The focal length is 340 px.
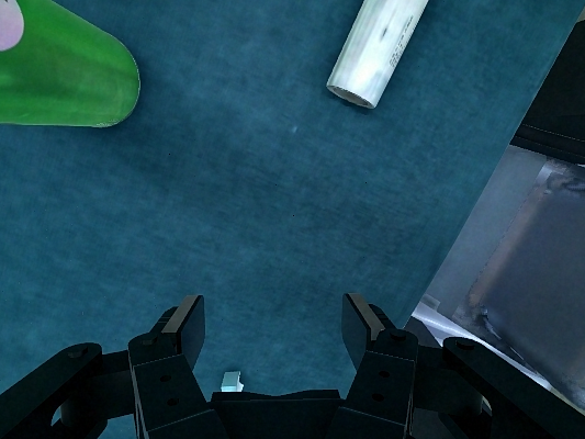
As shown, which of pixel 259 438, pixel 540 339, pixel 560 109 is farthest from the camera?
pixel 560 109

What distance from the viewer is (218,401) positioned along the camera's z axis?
0.08 metres

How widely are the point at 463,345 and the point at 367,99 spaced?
0.557 feet

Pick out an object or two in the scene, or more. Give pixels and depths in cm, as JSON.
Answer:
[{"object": "long roll", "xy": [385, 18], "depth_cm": 21.3}]

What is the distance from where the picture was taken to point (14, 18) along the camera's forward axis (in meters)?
0.13

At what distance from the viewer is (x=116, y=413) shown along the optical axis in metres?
0.10

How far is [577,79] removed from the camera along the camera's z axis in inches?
16.53

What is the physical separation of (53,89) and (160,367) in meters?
0.14

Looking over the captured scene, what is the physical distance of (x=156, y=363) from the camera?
0.274 ft

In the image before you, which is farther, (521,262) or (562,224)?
(521,262)

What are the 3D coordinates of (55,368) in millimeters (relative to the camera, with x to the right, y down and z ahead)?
(-63, 39, 89)

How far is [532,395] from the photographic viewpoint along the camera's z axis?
8.2cm

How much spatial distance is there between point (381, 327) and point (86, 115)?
0.658 feet

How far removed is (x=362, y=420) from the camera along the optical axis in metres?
0.06

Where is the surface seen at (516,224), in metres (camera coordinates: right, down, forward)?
(0.287, 0.006, 0.451)

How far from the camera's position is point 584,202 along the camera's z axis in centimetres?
38.1

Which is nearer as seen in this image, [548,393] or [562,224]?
[548,393]
